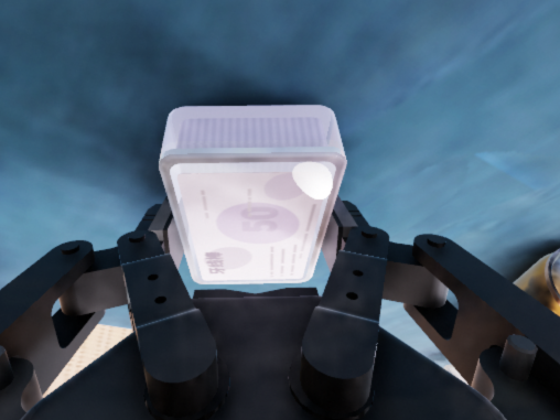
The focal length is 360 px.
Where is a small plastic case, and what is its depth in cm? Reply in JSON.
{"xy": [213, 178], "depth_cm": 11.1}
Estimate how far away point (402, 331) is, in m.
0.326
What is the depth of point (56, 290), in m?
0.091
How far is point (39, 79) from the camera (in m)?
0.114
